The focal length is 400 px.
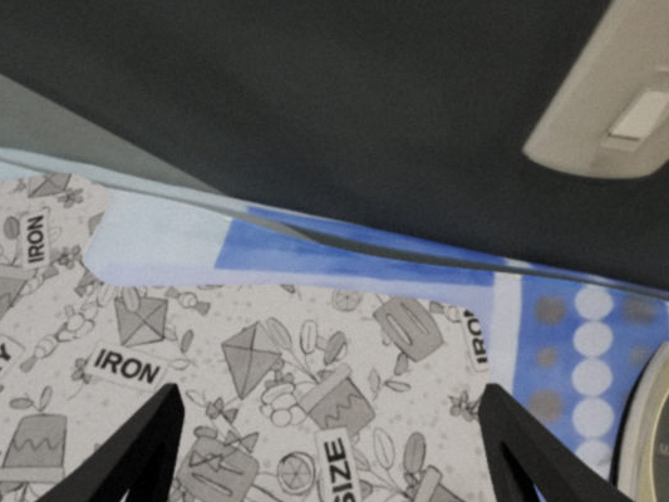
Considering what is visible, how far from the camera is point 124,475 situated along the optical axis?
0.279 ft

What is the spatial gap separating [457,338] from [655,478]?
0.142 meters

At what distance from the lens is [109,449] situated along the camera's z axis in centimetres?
8.5

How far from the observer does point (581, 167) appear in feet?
0.825

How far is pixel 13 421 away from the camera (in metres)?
0.290

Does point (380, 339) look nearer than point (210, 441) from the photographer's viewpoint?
No

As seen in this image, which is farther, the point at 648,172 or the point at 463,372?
the point at 463,372

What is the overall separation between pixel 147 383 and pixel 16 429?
94mm

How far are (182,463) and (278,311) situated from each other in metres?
0.127

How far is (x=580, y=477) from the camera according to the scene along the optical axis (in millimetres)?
80

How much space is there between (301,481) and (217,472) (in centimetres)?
5.9

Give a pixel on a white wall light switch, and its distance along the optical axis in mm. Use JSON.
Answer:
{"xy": [626, 62], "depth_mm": 193}

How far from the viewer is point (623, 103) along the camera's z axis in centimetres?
21.0

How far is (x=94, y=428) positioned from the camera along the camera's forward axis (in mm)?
289

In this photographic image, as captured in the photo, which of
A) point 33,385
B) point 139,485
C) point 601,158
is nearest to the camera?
point 139,485

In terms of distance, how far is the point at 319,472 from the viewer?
11.03 inches

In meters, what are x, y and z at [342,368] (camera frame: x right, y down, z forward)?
(0.006, 0.091, 0.312)

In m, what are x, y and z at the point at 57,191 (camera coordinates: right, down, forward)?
(-0.264, -0.057, 0.378)
